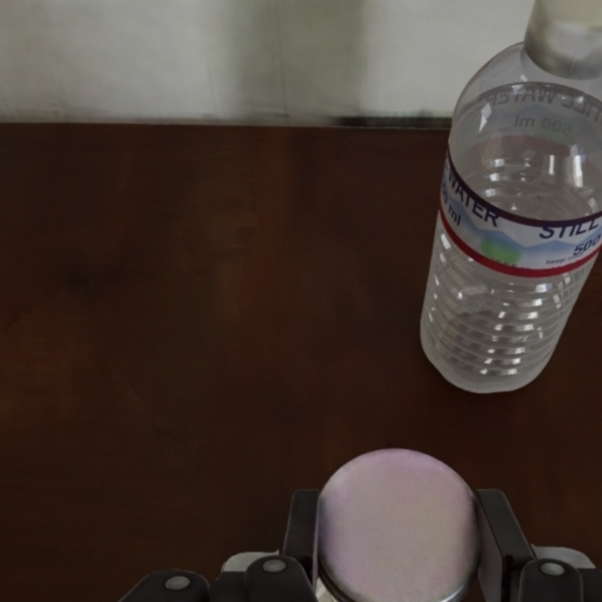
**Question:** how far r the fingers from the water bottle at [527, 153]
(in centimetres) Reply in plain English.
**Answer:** My estimate: 12.1 centimeters.

